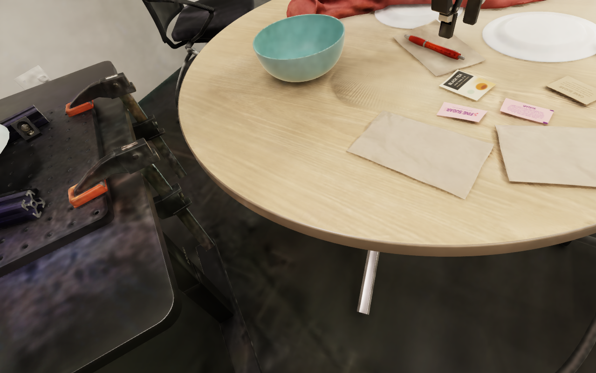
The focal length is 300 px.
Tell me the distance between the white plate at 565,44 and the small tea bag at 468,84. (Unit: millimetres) 190 mm
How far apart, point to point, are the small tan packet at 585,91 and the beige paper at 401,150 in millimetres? 285 mm
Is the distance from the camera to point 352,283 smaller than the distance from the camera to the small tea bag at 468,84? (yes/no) No
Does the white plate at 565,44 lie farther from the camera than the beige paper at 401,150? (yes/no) Yes
